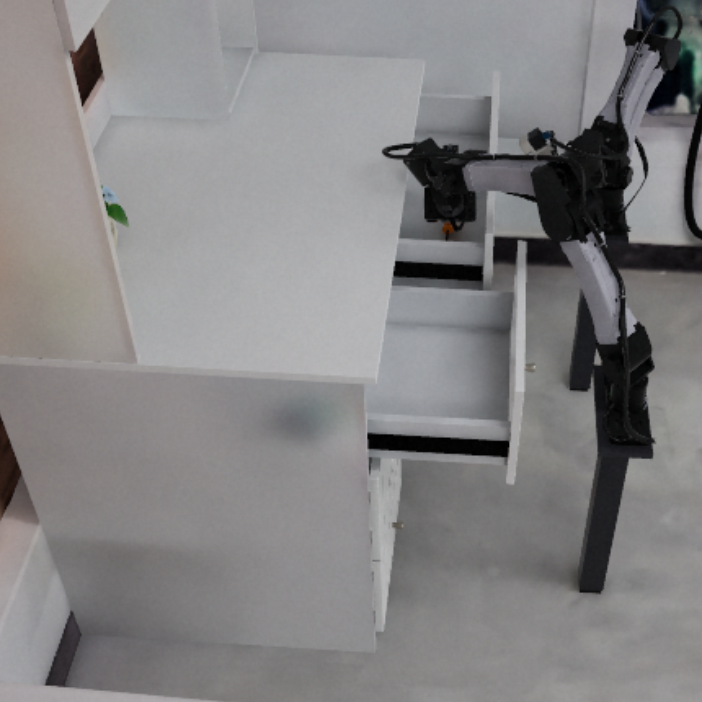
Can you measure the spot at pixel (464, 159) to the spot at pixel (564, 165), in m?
Straight line: 0.18 m.
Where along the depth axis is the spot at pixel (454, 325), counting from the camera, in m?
About 2.10 m.
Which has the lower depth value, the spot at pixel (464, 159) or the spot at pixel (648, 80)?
Closer: the spot at pixel (464, 159)
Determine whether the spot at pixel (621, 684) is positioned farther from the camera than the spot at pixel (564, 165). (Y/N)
Y
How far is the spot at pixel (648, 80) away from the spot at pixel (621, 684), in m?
Straight line: 1.24 m.
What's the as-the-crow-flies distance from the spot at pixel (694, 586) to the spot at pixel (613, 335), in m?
Looks like 0.74 m.
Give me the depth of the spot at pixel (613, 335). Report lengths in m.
I'd estimate 1.86 m.
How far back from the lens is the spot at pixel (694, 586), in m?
Somewhere near 2.30 m.
